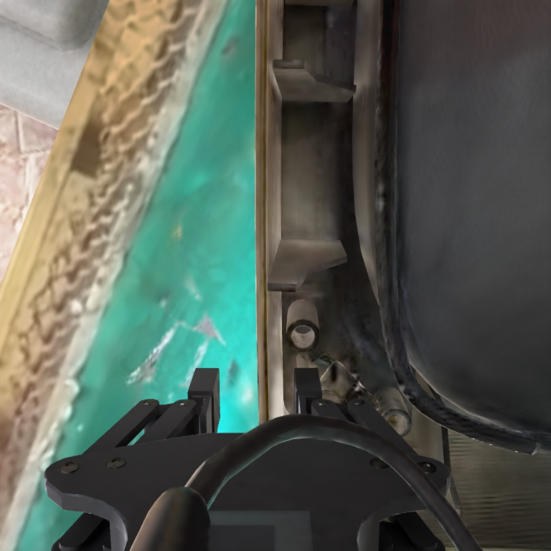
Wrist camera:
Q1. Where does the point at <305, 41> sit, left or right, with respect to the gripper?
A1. right

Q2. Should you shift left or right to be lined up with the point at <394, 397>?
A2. right

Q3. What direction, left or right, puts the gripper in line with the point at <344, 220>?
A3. right

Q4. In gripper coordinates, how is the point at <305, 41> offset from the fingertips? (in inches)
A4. right: 0.8 in, up: 4.9 in, forward: 3.4 in

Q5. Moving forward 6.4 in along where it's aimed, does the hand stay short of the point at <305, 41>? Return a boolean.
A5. false

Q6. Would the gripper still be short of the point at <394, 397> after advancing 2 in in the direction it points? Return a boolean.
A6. true

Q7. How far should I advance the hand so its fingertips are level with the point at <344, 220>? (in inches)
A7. 3.4 in

